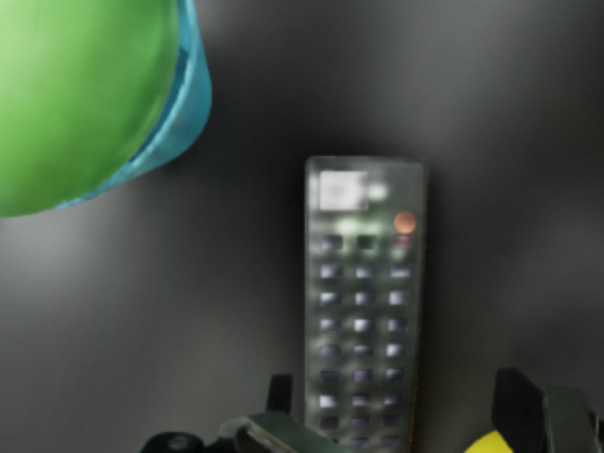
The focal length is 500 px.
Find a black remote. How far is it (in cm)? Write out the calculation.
Position in the image: (357, 282)
Opposite edges: (305, 315), (420, 319)
Size in the image = √((420 − 305)² + (319 − 315)²) = 115 px
True size ≈ 4.4 cm
Depth = focal length × true size ÷ size in the image = 500 × 4.4 ÷ 115 = 19.1 cm
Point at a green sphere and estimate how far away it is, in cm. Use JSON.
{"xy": [39, 25], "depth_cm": 6.3}
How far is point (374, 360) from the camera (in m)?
0.189
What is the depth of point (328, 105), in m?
0.191
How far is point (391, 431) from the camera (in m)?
0.196
